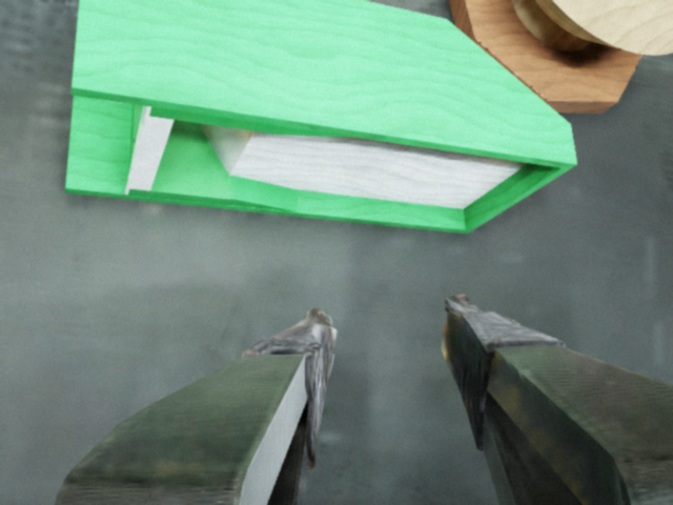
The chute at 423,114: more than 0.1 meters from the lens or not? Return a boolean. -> True
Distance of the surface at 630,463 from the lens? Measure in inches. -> 2.9 inches.
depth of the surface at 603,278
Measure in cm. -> 26.7 centimeters.
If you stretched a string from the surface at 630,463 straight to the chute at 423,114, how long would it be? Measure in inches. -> 4.9 inches.
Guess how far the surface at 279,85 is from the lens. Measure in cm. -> 16.9 centimeters.
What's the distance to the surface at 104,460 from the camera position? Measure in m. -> 0.080 meters.
